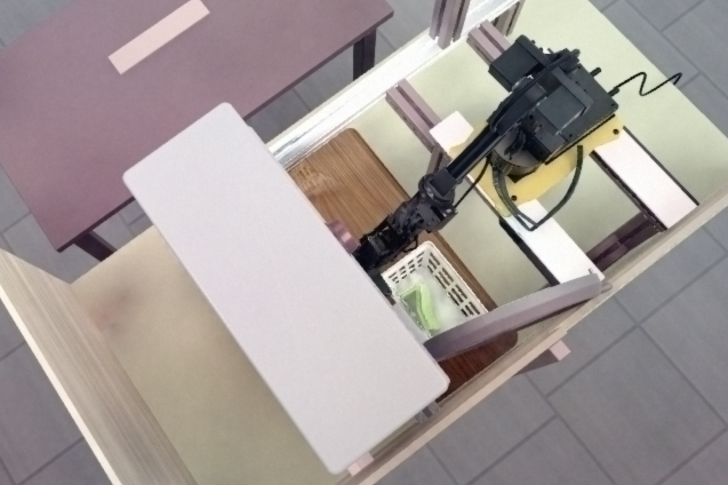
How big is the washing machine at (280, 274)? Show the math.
Real span: about 37.5 cm
Endpoints: (179, 132), (393, 432)
Span in the image = sqrt((393 - 179)^2 + (432 - 132)^2) = 369 px
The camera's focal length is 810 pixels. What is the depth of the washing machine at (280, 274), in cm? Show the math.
Distance = focal length * real span / span in the image = 810 * 37.5 / 369 = 82.3 cm
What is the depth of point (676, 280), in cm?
207.7
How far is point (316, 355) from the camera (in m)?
0.794
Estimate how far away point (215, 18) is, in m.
1.603
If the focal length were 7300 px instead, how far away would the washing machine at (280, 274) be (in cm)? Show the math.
Distance = focal length * real span / span in the image = 7300 * 37.5 / 369 = 741.9 cm
